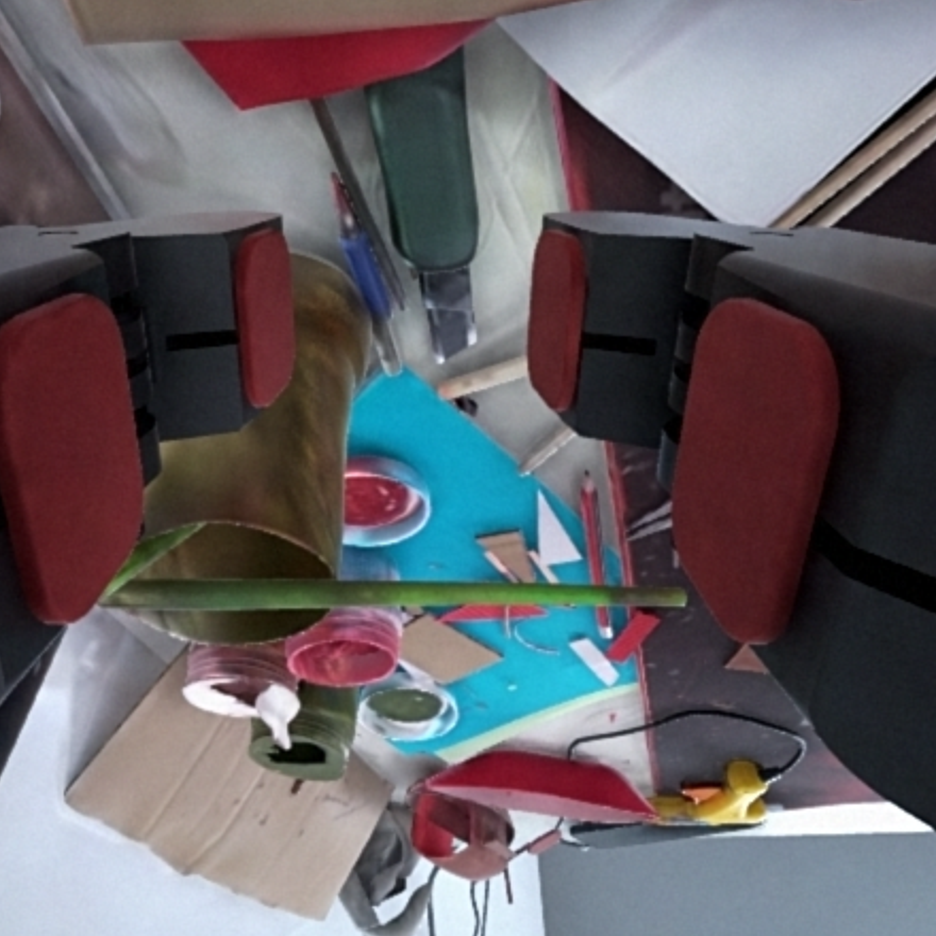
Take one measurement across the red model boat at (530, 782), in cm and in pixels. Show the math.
Real size ~ 17.7 cm
Opposite edges: (442, 770), (644, 798)
Size in the image = sqrt((644 - 442)**2 + (798 - 770)**2) = 204 px
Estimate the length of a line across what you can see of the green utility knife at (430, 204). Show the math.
Real size ~ 2.8 cm
Opposite edges: (387, 208), (478, 200)
Size in the image = sqrt((478 - 387)**2 + (208 - 200)**2) = 91 px
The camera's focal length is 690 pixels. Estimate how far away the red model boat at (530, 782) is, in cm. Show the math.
Distance = focal length * real size / size in the image = 690 * 17.7 / 204 = 59.9 cm
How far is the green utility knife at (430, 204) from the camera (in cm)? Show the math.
Distance = focal length * real size / size in the image = 690 * 2.8 / 91 = 21.2 cm
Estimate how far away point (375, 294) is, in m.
0.246
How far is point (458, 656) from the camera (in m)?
0.441
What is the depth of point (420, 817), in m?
0.609
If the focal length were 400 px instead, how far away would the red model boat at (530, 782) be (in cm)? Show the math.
Distance = focal length * real size / size in the image = 400 * 17.7 / 204 = 34.7 cm
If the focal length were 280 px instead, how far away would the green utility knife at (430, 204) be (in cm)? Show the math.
Distance = focal length * real size / size in the image = 280 * 2.8 / 91 = 8.6 cm
